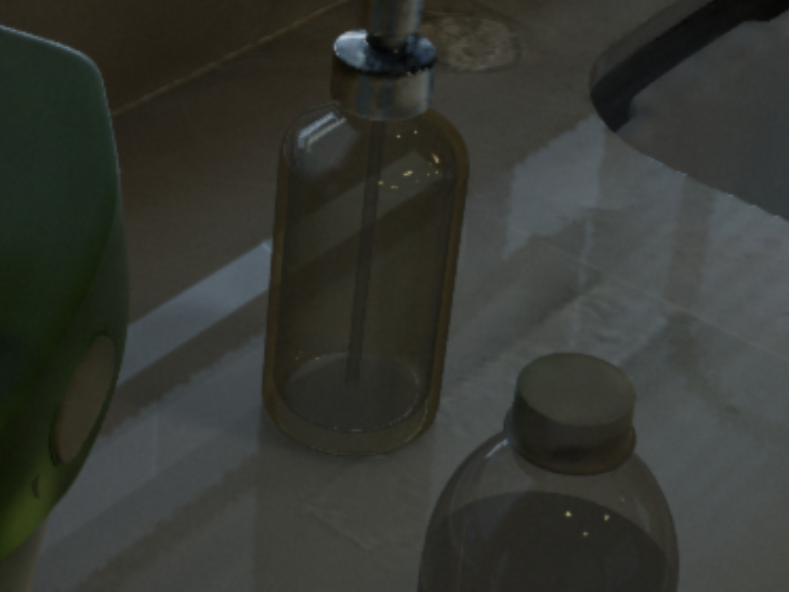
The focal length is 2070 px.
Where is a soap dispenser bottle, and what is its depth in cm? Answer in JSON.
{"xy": [379, 223], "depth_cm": 71.4}
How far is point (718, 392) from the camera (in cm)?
83.2
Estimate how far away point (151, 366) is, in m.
0.804
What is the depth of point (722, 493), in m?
0.777
